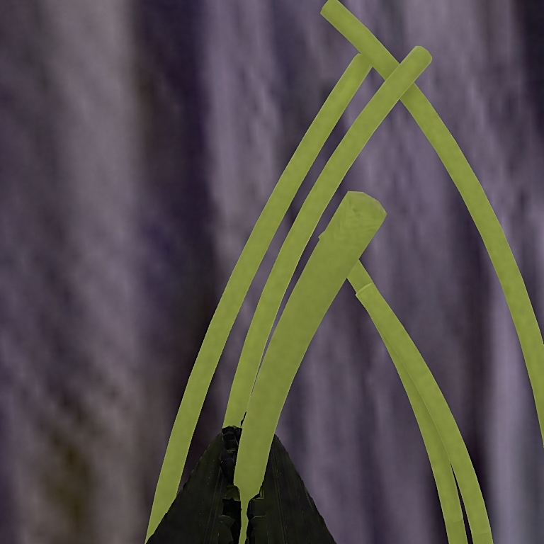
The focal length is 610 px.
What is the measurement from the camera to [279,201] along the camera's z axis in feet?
0.35

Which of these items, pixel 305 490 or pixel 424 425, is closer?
pixel 305 490

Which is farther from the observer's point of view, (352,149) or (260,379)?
(352,149)

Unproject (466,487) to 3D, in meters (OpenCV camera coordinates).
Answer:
(0.035, 0.039, 0.111)

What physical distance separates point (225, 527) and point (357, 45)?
0.09 metres

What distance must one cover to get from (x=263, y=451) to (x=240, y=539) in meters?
0.02

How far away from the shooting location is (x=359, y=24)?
110mm

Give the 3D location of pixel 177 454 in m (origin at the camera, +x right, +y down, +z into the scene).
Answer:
(-0.016, 0.031, 0.103)

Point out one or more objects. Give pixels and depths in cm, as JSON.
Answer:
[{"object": "yellow green runner", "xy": [166, 486], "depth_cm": 10.3}, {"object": "green plant", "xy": [365, 212], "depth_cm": 4.8}]

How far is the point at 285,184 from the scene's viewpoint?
0.11 m

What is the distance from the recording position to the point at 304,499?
71mm

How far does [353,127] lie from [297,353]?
0.06 m

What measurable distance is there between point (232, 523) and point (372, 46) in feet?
0.27

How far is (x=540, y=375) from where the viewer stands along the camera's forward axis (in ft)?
0.34

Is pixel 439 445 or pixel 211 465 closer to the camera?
pixel 211 465

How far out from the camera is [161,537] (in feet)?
0.20

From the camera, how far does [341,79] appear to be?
0.11 meters

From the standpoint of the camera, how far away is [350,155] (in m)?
0.10
